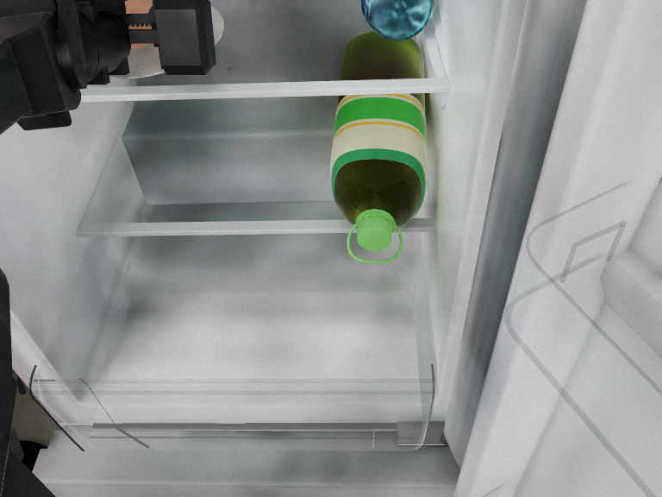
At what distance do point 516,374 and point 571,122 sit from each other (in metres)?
0.195

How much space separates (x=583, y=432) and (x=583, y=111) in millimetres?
271

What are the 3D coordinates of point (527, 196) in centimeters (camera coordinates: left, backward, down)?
(-11.9, -37.0, -3.2)

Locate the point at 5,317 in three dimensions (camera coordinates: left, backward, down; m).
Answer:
(0.105, -0.197, 0.022)

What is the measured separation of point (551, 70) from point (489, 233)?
0.146 m

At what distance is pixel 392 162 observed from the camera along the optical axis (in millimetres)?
595

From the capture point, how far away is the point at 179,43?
1.632ft

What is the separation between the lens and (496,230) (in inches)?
16.58

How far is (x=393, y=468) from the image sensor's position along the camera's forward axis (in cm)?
68.4

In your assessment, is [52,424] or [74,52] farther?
[52,424]

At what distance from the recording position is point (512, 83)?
0.352 meters

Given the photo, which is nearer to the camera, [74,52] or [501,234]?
[74,52]

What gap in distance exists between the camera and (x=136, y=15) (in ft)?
1.649

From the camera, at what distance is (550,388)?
0.429m

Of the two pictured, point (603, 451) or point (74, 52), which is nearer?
point (74, 52)

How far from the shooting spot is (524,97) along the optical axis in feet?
1.128

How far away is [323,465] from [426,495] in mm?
121
